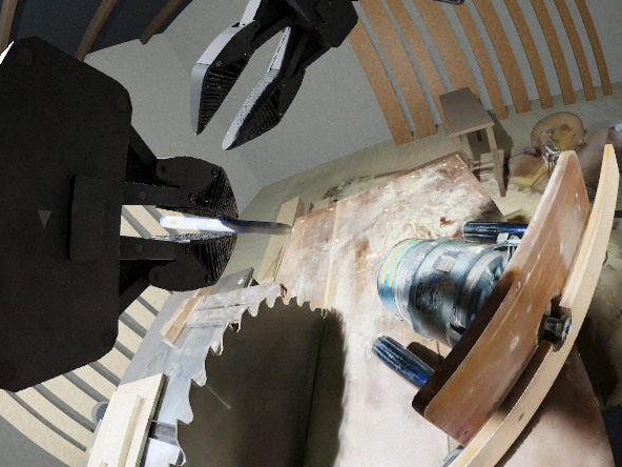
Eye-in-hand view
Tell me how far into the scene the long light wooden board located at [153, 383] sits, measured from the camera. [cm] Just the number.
58.0
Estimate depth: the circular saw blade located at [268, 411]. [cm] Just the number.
29.6
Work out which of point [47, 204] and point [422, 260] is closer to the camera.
point [47, 204]
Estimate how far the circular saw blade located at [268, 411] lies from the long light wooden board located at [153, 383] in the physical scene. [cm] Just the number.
46.8
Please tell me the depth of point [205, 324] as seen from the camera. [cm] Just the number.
68.8
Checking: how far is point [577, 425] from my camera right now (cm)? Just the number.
16.3
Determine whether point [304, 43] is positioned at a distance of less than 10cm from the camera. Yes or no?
no
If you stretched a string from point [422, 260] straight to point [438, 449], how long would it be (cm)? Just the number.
22.5
